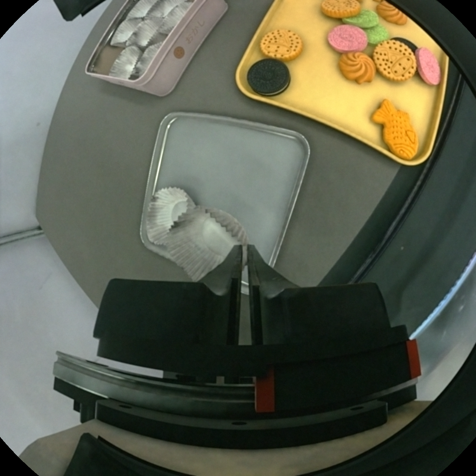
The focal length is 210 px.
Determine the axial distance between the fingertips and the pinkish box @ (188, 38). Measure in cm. 22.4 cm
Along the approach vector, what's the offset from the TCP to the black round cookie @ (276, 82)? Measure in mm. 149 mm
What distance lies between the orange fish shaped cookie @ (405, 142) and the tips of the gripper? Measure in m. 0.180 m
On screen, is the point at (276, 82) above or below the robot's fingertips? above
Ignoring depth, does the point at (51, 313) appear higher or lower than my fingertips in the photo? lower
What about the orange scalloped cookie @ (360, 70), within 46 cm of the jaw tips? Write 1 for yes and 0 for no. 1
